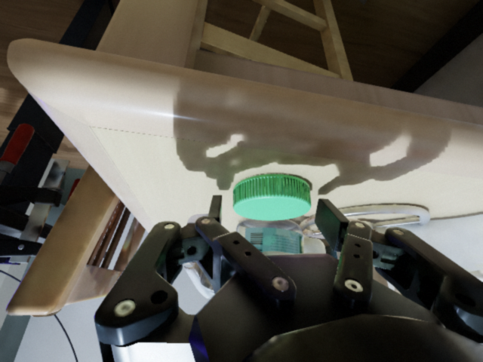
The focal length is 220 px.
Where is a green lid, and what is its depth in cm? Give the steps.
Position in the image: (284, 190)
Opposite edges: (233, 197), (310, 197)
Size in pixels = 310 - 233 = 77 px
Physical size: about 5.5 cm
Distance = focal length * physical size / size in pixels = 220 * 5.5 / 77 = 15.7 cm
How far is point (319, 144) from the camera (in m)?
0.119
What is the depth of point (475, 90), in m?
0.701
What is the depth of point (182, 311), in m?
0.077
